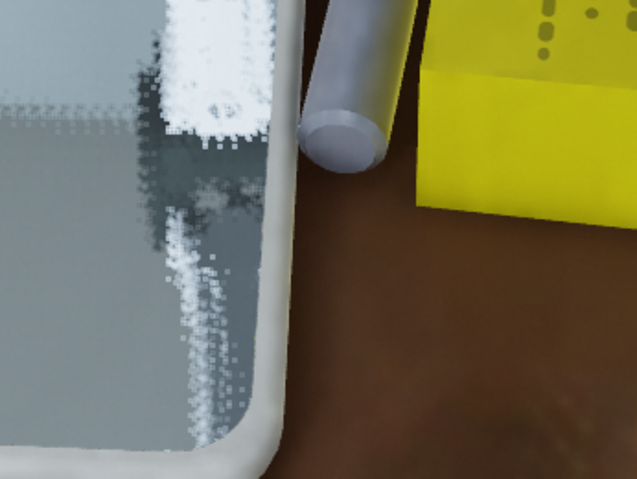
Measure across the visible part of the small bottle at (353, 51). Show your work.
True size ≈ 2.5 cm
Opposite edges: (318, 43), (404, 64)
Size in the image = sqrt((404 - 318)^2 + (64 - 43)^2) = 89 px
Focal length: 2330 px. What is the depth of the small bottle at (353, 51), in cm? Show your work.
Depth = focal length * true size / size in the image = 2330 * 2.5 / 89 = 65.4 cm
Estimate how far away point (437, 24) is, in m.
0.633
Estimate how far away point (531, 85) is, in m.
0.616
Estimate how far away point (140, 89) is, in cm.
67.8
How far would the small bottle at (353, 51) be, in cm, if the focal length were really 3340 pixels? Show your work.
Depth = focal length * true size / size in the image = 3340 * 2.5 / 89 = 93.8 cm
